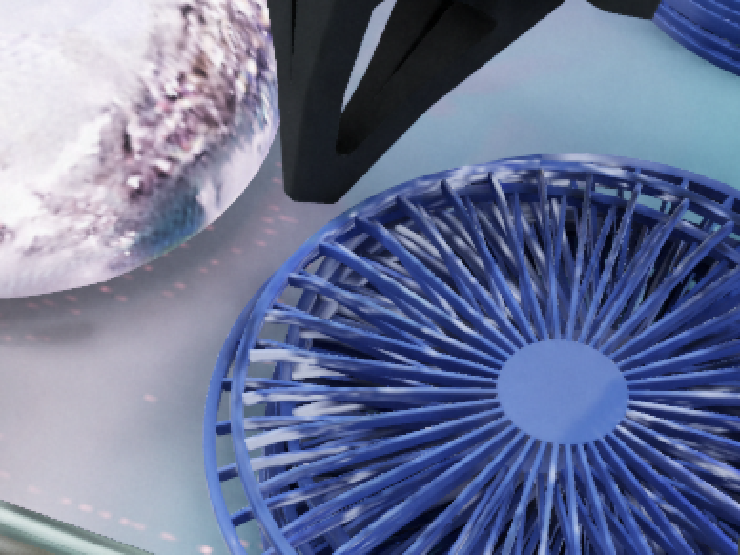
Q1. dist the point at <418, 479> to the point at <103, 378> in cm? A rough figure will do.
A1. About 10 centimetres

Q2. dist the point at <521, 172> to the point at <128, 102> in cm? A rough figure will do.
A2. About 10 centimetres

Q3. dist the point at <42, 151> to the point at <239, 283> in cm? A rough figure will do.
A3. About 7 centimetres

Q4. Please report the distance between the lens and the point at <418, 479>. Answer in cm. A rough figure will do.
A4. About 38 centimetres

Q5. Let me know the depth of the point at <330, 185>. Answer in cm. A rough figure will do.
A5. About 43 centimetres

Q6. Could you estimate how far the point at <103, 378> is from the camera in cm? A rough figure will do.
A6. About 45 centimetres

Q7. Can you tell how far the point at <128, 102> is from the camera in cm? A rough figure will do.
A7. About 44 centimetres

